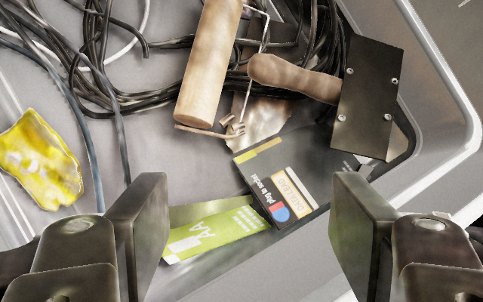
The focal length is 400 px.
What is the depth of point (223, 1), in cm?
33.4
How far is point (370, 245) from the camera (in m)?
0.078
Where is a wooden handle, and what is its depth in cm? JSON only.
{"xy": [206, 97], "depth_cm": 31.8}
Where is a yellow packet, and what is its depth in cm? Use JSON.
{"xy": [35, 140], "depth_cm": 31.6}
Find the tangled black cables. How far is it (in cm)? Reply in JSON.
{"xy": [139, 101], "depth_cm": 33.9}
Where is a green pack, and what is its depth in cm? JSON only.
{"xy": [235, 221], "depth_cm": 33.2}
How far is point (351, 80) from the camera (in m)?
0.319
